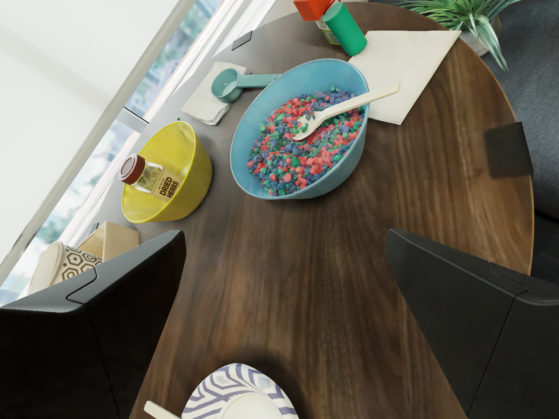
### In terms of depth, which comes first from the camera: the green cylinder @ (343,19) or the spoon @ (352,104)?
The spoon.

### Along the optical axis, what's the offset from the spot at pixel (110,268) to the spot at pixel (223,64)?
49.6 centimeters.

### How far back from the lens is the blue bowl @ (300,76)?
36.4 centimeters.

### depth of the teal measuring scoop @ (226,89)
55.0 centimeters.

### Depth estimate for the spot at pixel (491,18), please.
90.6 centimeters.

